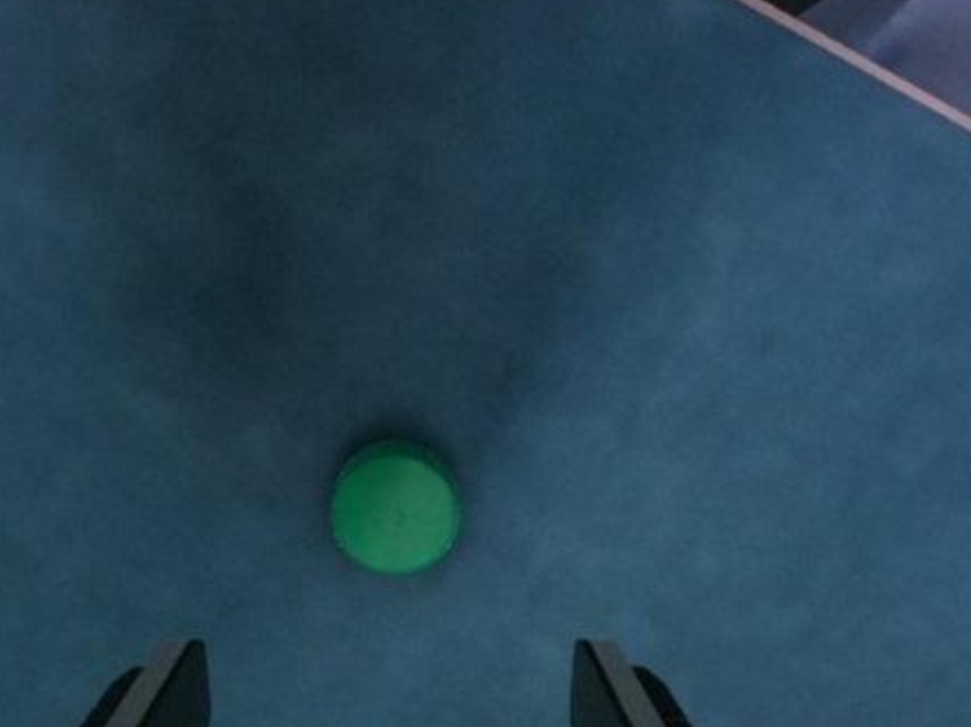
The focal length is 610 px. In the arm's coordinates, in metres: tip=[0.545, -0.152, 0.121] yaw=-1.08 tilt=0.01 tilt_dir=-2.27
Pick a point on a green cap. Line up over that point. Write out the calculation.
Green cap: pixel (421, 516)
Going straight down, the gripper lands at: (395, 531)
Gap right in the image ≈ 0.009 m
Gap up in the image ≈ 0.006 m
Image right, in the arm's axes = (cos(yaw), sin(yaw)) = (cos(-1.08), sin(-1.08)) = (0.471, -0.882)
Image up, in the arm's axes = (-sin(yaw), cos(yaw)) = (0.882, 0.471)
Move = gap right * image right + gap up * image up = 0.009 * (0.471, -0.882) + 0.006 * (0.882, 0.471) = (0.010, -0.005) m
Target = tip + move = (0.545, -0.152) + (0.010, -0.005) = (0.555, -0.157) m
Length of the move = sqrt(0.010^2 + (-0.005)^2) = 0.011 m
Lined up to begin with (within 0.02 m)? 0.011 < 0.02, so yes
